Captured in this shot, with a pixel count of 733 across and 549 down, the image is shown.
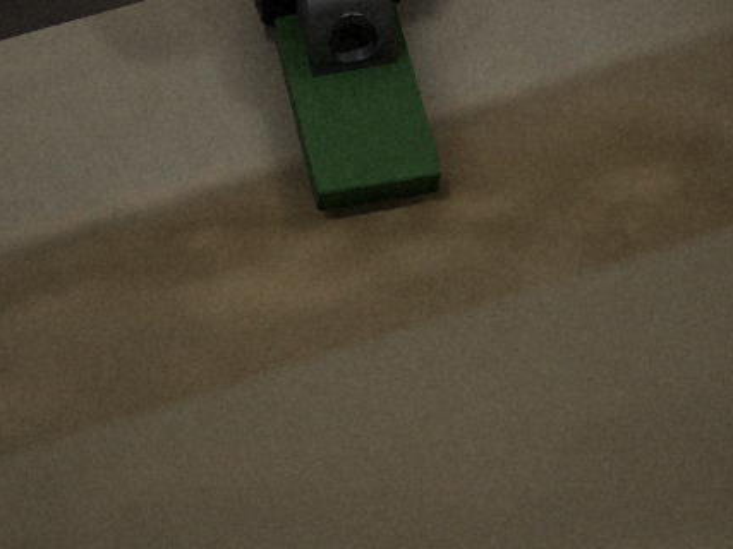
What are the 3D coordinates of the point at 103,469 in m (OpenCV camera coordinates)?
(-0.045, 0.033, 0.382)

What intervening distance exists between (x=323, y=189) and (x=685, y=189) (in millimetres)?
67

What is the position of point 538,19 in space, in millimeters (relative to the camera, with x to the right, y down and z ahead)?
(33, -49, 426)

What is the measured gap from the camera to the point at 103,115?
0.412 m

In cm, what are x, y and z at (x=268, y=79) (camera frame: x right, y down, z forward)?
(-1.8, -3.6, 41.7)

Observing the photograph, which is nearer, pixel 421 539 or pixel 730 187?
pixel 421 539

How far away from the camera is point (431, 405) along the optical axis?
39.0cm

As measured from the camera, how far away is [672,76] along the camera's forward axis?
422mm

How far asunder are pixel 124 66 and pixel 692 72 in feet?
0.351

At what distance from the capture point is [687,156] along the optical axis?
41.4 centimetres

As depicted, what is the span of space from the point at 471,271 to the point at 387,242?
0.63 inches

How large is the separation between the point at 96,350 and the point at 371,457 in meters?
0.052

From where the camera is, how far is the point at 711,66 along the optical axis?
42.3 centimetres

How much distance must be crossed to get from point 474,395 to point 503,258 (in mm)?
28

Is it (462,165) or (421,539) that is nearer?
(421,539)

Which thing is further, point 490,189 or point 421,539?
point 490,189

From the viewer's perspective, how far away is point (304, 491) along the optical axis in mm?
381

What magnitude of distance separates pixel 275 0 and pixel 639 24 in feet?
0.231

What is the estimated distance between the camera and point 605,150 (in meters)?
0.414

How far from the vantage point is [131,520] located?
0.378 metres

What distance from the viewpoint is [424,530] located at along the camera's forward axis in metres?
0.379
